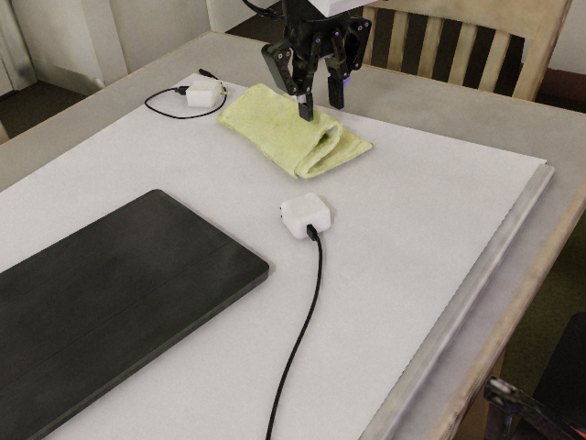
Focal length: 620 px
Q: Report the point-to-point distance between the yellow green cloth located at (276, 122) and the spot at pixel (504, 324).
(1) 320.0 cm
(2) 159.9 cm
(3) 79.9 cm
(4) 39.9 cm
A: 4
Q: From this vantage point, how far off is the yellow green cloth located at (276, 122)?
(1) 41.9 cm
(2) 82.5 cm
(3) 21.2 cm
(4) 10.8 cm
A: 2
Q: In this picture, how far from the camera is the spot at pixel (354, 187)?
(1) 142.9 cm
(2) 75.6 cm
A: 2
